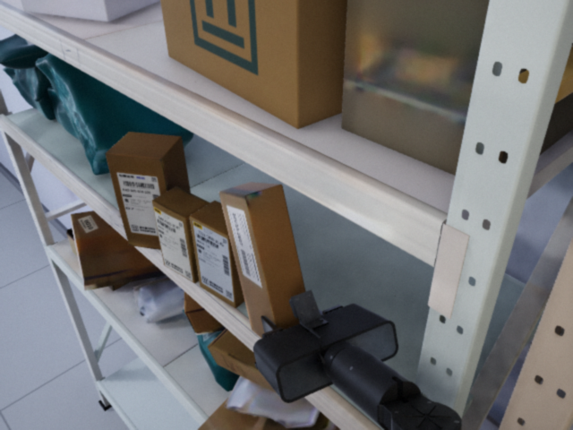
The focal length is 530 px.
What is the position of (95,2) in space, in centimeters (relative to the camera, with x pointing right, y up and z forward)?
(-33.4, 37.1, 91.7)

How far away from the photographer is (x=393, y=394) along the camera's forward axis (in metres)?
0.460

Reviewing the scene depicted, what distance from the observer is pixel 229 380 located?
1.235 meters

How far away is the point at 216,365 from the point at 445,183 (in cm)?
91.1

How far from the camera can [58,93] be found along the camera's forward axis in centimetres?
123.3

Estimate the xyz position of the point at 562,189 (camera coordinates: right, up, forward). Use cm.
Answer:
(41.7, 3.9, 79.4)

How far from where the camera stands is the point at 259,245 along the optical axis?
2.102 feet

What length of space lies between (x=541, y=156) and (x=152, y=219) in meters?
0.652

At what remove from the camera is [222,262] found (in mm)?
815

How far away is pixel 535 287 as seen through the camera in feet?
2.220

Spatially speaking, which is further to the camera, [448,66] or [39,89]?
[39,89]

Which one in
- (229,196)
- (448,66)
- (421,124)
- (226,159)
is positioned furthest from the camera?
(226,159)

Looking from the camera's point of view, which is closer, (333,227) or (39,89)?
(333,227)

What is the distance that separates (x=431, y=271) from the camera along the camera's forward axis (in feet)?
3.017

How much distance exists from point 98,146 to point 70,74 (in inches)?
7.88

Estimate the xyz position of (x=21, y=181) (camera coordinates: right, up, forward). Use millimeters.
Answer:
(-826, 104, 1635)

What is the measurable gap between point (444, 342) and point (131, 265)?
118.3 cm

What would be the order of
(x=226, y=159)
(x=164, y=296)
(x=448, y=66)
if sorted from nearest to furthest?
(x=448, y=66) → (x=226, y=159) → (x=164, y=296)

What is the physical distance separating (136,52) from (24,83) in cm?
81.9

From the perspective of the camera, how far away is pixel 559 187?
79.7cm

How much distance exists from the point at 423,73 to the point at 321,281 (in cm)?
49.7

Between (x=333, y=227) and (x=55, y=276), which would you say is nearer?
(x=333, y=227)

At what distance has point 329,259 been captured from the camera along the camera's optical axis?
0.952m
